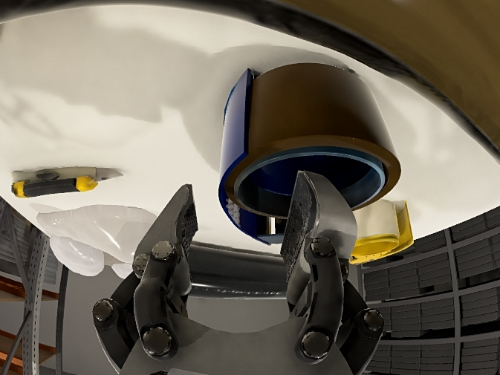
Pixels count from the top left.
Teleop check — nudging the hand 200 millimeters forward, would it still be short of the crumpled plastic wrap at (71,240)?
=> No
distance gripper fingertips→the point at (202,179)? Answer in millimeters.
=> About 107 millimeters.
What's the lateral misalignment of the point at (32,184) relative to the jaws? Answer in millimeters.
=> 232 millimeters left, roughly.
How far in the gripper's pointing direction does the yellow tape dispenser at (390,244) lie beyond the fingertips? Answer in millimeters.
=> 62 millimeters or so.
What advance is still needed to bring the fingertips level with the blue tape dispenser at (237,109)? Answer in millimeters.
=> 12 millimeters ahead.
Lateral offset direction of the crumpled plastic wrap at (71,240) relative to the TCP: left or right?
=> That's left.
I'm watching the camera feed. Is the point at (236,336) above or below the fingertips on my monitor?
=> In the photo, the point at (236,336) is below the fingertips.
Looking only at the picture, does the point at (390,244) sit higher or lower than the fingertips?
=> The point at (390,244) is lower in the picture.
